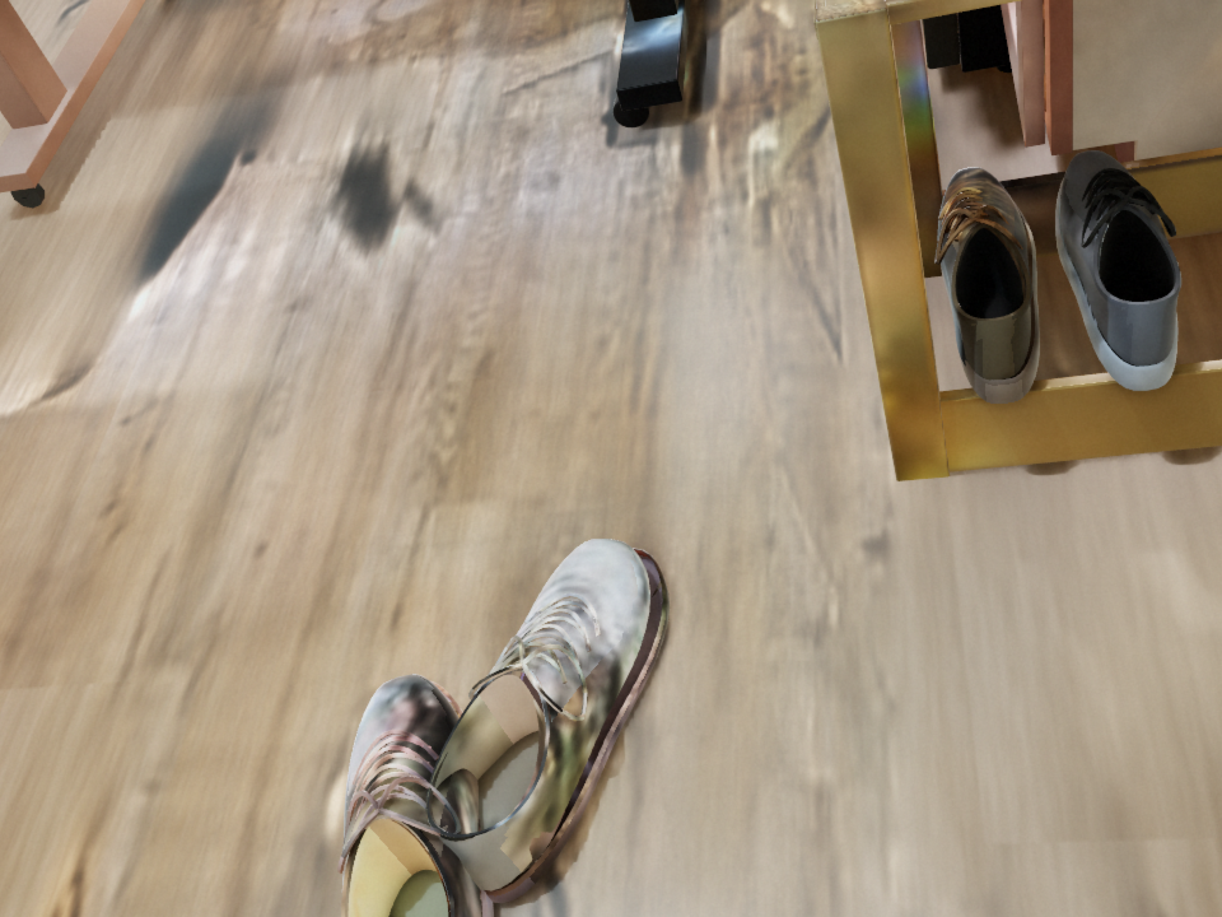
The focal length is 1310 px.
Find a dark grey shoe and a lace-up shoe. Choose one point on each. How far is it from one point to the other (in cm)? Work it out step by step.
Dark grey shoe: at (1110, 214), depth ≈ 103.3 cm
Lace-up shoe: at (595, 597), depth ≈ 107.6 cm
Gap across the image ≈ 50.8 cm
Depth gap = 107.6 - 103.3 = 4.3 cm
Straight-line distance = √(gap across the image² + depth gap²) = √(50.8² + 4.3²) = 51.0 cm
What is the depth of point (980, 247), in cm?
109.1
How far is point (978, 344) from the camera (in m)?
1.021
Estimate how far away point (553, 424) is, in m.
1.308
